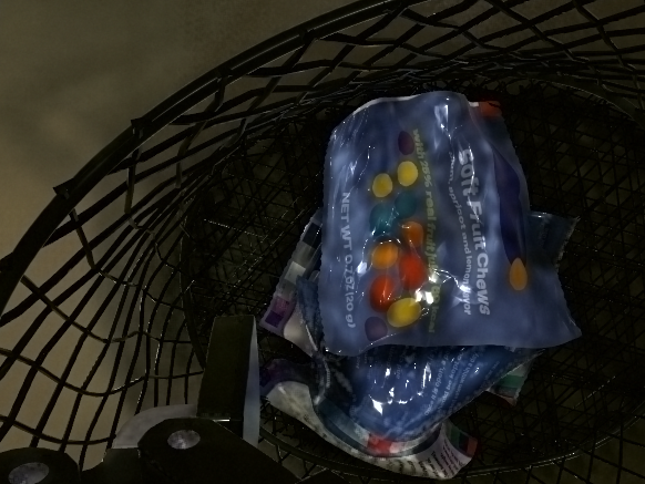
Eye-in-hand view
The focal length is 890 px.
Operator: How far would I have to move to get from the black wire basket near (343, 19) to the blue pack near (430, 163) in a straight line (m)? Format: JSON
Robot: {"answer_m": 0.091}
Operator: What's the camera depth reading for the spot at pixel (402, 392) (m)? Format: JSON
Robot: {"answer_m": 0.234}
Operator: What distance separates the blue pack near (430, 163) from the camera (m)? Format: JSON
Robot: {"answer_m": 0.217}
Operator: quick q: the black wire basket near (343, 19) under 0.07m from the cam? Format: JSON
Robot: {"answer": false}
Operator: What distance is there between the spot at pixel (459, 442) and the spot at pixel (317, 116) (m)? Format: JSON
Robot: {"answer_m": 0.104}
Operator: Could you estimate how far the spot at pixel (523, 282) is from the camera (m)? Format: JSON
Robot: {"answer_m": 0.223}
